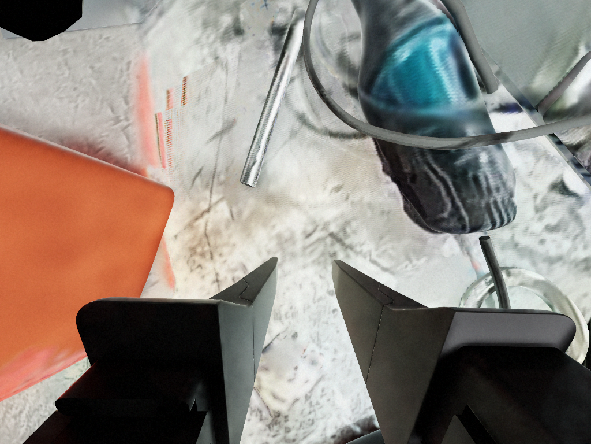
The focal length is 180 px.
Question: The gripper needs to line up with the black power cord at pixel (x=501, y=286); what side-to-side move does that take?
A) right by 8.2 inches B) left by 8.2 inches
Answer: A

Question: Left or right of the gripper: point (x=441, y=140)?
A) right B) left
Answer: A

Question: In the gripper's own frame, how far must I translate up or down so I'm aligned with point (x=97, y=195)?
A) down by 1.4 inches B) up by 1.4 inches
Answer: B

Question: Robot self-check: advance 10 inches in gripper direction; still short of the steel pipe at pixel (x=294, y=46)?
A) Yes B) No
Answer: B

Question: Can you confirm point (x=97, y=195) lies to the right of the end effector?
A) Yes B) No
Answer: B

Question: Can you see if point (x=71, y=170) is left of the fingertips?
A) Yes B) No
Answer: A

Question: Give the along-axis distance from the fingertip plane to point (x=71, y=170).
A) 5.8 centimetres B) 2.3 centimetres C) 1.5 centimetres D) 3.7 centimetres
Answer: A

